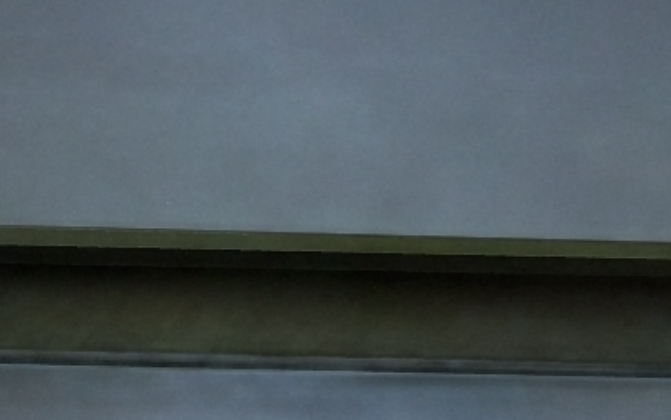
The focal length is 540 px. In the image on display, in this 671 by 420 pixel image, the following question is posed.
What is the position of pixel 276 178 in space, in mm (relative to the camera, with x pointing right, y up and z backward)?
(-7, 4, -69)

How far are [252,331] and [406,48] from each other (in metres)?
0.068

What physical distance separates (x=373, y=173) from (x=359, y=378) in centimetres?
4.9

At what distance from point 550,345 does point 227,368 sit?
0.205 feet

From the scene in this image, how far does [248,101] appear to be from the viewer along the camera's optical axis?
0.212 ft

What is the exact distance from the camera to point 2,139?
7.0cm

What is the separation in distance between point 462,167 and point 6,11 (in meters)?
0.051

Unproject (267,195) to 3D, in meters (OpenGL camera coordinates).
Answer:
(-0.008, 0.002, -0.070)

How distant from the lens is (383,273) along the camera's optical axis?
0.124 meters

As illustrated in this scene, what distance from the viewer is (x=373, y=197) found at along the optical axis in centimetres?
6.8

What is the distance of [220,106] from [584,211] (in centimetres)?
4.6

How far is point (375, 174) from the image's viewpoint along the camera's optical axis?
6.7cm

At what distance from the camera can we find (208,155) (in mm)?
68

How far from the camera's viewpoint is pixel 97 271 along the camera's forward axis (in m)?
0.129

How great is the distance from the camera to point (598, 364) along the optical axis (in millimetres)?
95

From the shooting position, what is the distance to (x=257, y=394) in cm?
10.3

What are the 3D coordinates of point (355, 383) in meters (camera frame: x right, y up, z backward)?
(0.004, -0.033, -0.100)

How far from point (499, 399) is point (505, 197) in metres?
0.051
